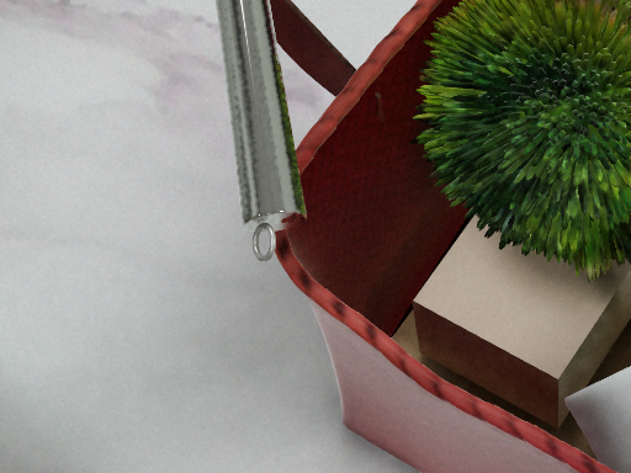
Prompt: Checking: how far is the shiny metal scoop at (244, 62) from my camera right now?
Response: 0.521 metres.

Prompt: How far is the surface at (115, 69) from where the picture was taken?
Response: 0.811 metres.

Prompt: Looking at this photo, what's the depth of the surface at (520, 315)?
Response: 0.610 metres.

